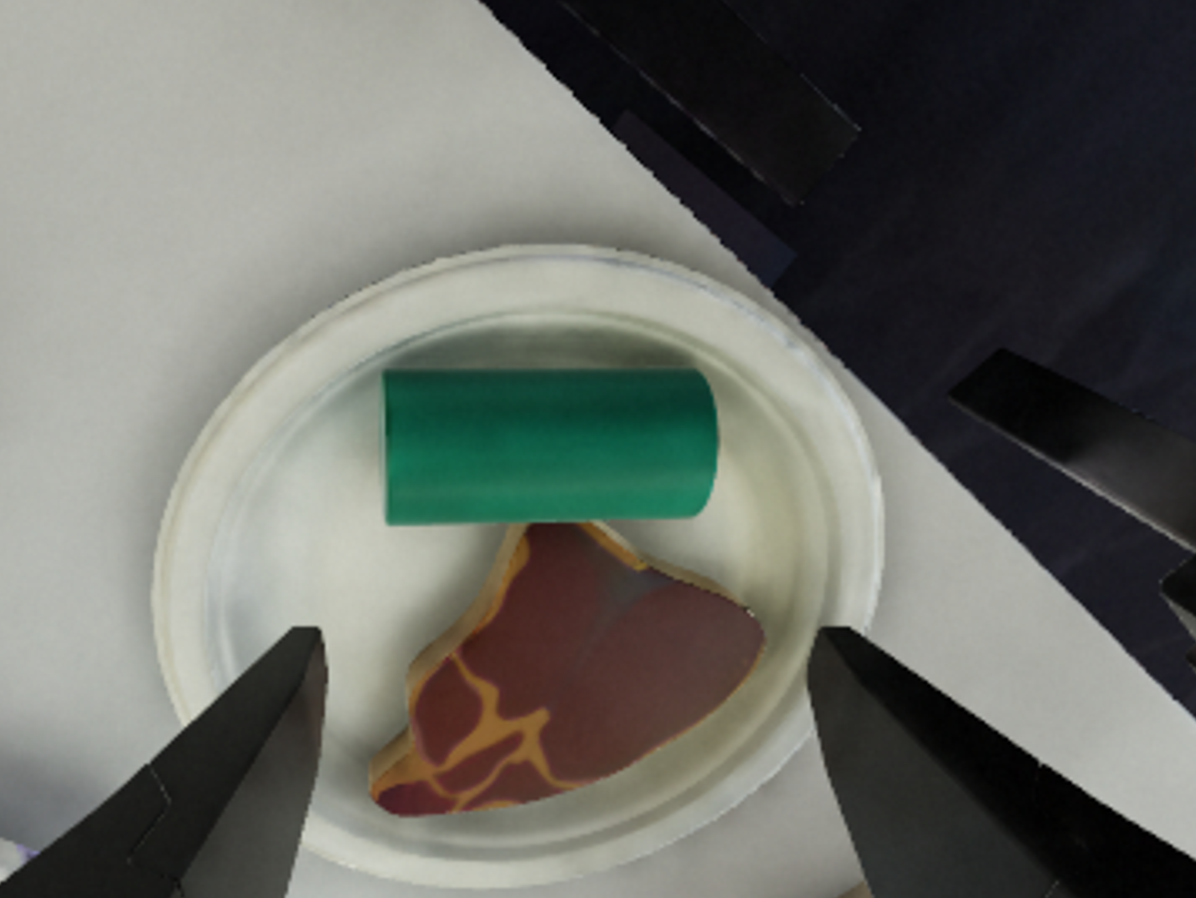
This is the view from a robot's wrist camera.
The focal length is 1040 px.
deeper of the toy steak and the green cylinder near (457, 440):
The toy steak
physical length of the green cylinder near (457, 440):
6.1 centimeters
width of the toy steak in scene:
5.4 centimeters
